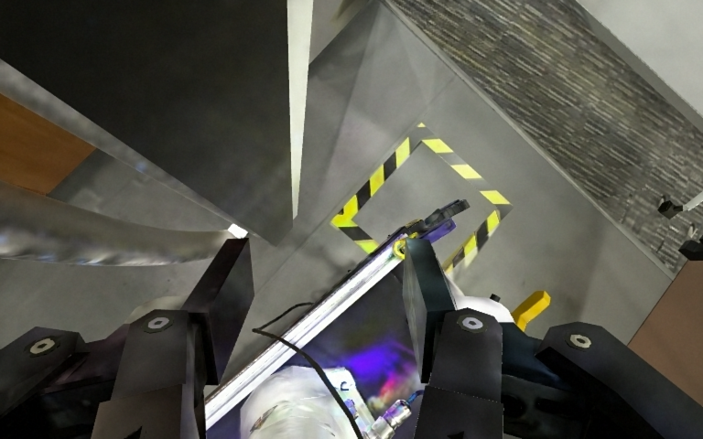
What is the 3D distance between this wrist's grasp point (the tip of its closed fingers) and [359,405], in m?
0.50

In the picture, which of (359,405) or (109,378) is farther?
(359,405)

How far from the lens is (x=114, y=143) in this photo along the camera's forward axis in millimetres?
139

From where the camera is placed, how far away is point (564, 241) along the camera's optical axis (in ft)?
5.21

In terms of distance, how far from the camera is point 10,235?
14.1cm

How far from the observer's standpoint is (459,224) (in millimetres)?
1534

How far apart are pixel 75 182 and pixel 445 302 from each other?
1.55 metres

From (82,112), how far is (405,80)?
5.045 ft

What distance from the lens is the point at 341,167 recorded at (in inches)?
58.61

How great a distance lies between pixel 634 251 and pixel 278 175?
1658 millimetres

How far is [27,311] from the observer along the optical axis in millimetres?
1306

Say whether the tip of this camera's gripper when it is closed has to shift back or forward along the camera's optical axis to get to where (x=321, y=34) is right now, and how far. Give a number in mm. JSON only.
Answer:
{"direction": "forward", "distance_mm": 1167}

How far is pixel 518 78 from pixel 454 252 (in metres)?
0.71

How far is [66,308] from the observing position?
1.32 m

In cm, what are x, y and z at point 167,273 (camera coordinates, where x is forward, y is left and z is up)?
(137.5, 58.6, -17.1)

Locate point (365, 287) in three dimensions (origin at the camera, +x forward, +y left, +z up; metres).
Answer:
(0.573, -0.019, -0.091)

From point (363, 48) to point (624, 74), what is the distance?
40.92 inches

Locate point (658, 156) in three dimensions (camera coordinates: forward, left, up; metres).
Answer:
(1.678, -1.197, 0.244)

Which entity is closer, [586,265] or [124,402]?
[124,402]

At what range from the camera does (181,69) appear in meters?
0.14

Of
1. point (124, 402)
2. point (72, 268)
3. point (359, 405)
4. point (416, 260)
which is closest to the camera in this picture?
point (124, 402)

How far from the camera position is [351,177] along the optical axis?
1.49 meters

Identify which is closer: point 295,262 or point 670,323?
point 295,262

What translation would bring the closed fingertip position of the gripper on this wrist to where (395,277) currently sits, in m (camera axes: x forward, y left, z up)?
(0.476, -0.070, -0.068)

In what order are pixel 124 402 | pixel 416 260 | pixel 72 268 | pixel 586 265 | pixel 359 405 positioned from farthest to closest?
pixel 586 265, pixel 72 268, pixel 359 405, pixel 416 260, pixel 124 402

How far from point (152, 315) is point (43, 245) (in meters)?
0.11

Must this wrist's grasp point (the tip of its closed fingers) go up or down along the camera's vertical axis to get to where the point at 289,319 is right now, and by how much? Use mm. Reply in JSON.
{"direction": "down", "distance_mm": 316}
